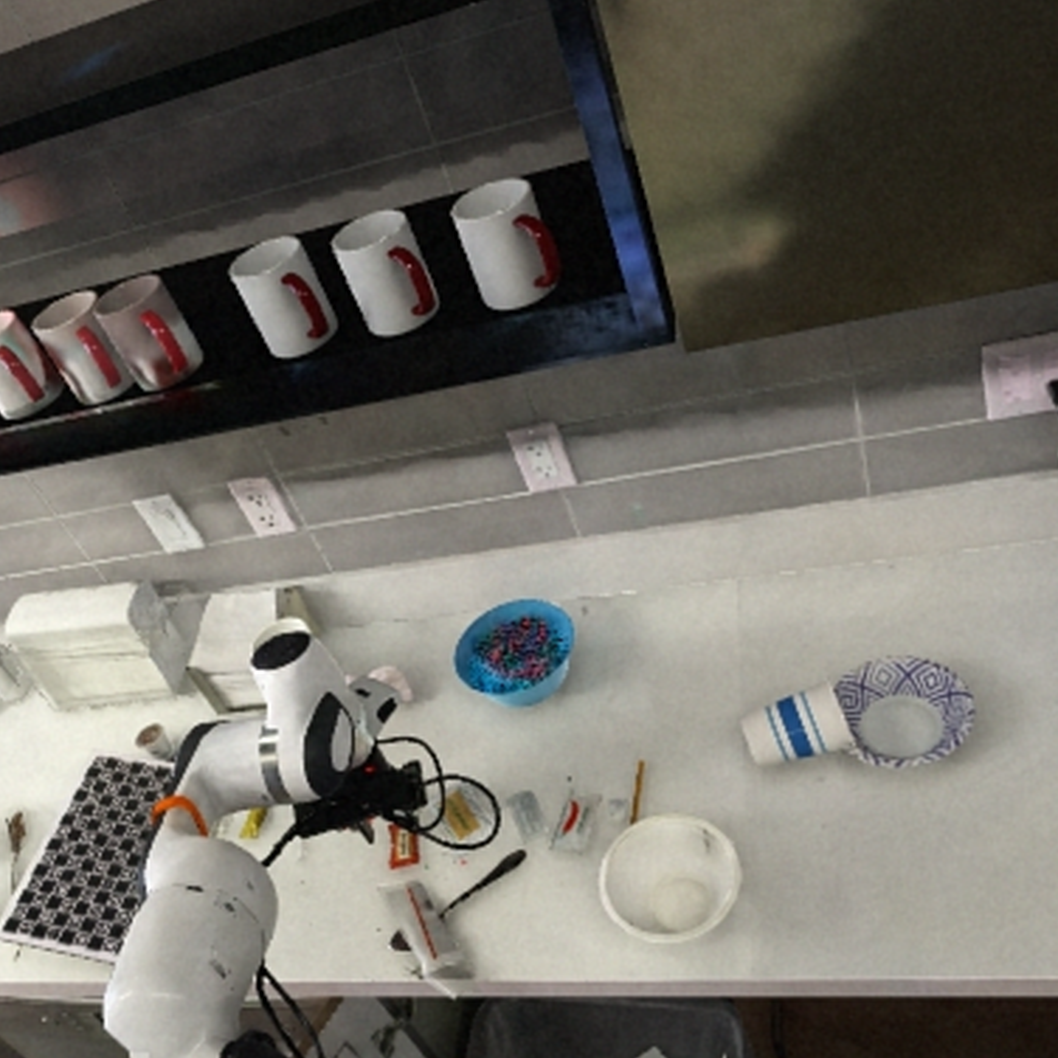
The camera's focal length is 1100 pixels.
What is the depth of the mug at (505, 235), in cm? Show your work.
Actual size ≈ 11.9 cm
Edge pixels: (486, 183), (531, 303)
Apparent size = sqrt((531 - 486)^2 + (303 - 183)^2) = 128 px
Depth = focal length * actual size / apparent size = 1100 * 11.9 / 128 = 102.3 cm
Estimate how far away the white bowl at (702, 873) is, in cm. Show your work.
Actual size ≈ 15.4 cm
Edge pixels: (600, 877), (742, 877)
Apparent size = 742 - 600 = 142 px
Depth = focal length * actual size / apparent size = 1100 * 15.4 / 142 = 119.3 cm
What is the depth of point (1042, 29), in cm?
75.1
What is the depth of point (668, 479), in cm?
149.3
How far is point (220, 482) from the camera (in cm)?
162.8
